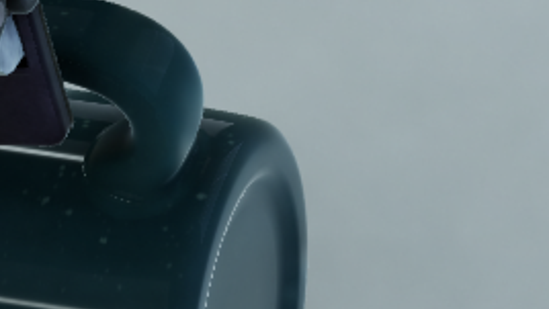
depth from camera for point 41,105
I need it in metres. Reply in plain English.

Point 41,105 sits about 1.1 meters away.

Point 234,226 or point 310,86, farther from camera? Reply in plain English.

Looks like point 310,86.

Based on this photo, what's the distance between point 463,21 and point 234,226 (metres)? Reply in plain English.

About 0.2 meters, straight-line.

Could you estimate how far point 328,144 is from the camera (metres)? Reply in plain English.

Around 1.3 meters.

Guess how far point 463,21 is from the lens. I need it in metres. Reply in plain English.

Roughly 1.4 meters.

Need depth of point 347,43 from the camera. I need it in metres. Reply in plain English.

It's about 1.4 meters away.

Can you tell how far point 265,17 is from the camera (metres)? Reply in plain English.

It's 1.4 meters away.

